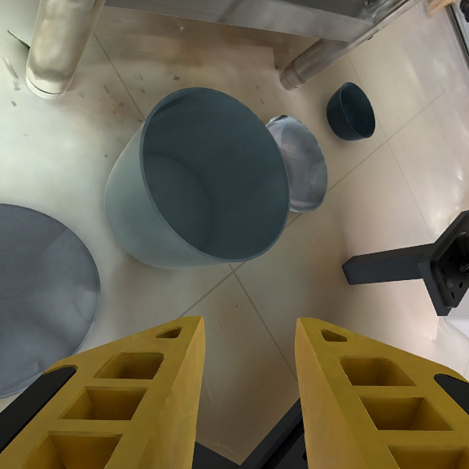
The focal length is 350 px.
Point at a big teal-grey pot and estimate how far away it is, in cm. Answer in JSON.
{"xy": [170, 208], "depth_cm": 45.9}
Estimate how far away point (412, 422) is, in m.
0.062
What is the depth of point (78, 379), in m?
0.063
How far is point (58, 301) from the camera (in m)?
0.358
